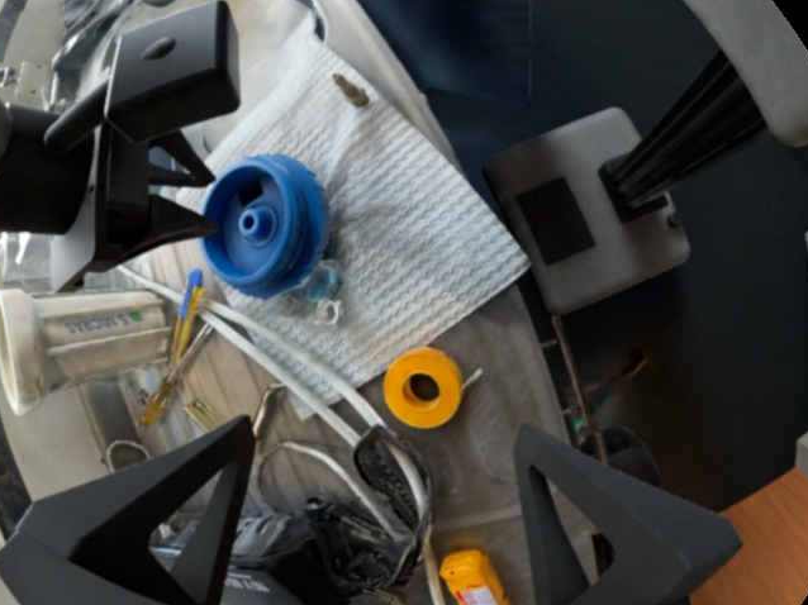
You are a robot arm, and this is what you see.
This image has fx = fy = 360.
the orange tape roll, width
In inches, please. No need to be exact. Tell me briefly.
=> 2 in, roughly.
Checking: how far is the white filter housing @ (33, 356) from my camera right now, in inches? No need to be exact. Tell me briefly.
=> It's 8 in away.
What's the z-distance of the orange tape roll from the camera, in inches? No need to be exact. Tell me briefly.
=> That's 9 in.
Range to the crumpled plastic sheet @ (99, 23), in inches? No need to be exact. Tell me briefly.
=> That's 14 in.
